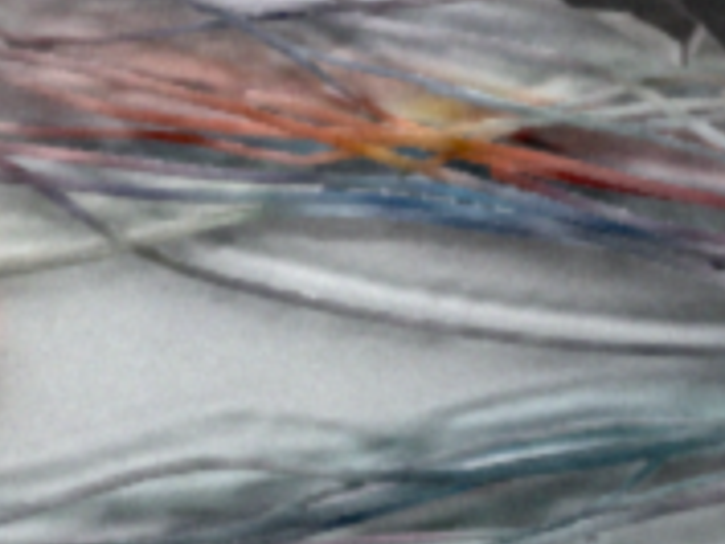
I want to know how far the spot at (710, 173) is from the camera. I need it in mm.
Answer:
Looks like 937 mm.
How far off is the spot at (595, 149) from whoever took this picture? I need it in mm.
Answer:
Estimated at 940 mm.
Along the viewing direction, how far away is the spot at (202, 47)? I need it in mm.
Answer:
953 mm.
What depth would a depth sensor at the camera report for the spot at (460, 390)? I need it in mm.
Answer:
Around 914 mm.
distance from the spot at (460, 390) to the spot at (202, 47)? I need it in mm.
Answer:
Approximately 73 mm.
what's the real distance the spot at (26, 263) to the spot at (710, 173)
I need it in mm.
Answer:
100 mm or so.
